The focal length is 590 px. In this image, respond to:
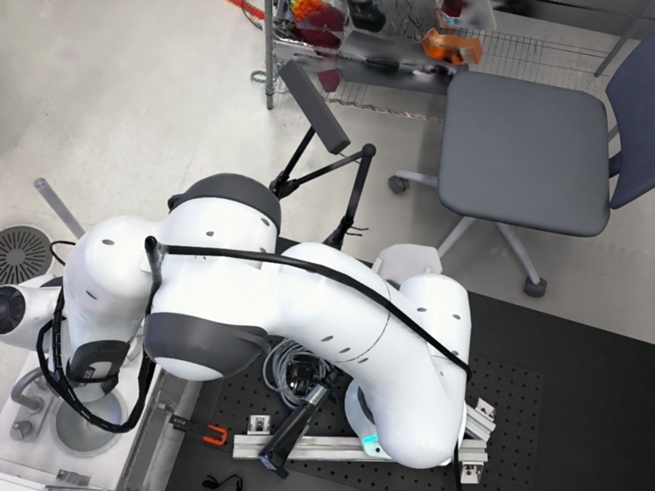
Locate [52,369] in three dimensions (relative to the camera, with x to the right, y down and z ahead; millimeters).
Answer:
(-392, 176, 838)

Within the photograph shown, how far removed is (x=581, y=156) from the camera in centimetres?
167.4

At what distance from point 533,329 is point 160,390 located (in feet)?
2.981

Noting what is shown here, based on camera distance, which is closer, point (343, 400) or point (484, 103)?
point (343, 400)

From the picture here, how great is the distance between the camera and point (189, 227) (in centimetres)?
58.0

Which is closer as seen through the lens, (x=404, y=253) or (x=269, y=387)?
(x=269, y=387)

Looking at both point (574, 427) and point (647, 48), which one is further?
point (647, 48)

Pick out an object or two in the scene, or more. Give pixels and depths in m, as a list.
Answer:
- enabling switch (298, 418): 1.034 m
- office chair (497, 145): 1.665 m
- faucet (15, 392): 1.189 m

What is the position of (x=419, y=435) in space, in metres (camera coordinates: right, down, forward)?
(0.109, 0.224, 0.696)

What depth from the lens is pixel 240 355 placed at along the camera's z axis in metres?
0.553

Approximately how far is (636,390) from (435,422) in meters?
0.716

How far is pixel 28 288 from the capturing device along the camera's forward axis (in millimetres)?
839

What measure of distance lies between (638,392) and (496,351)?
29.9 cm

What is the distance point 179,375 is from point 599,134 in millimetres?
1547

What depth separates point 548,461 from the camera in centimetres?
113.0

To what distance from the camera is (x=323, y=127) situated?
92.0 centimetres

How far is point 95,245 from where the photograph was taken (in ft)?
1.916

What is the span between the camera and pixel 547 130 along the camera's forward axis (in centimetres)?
169.8
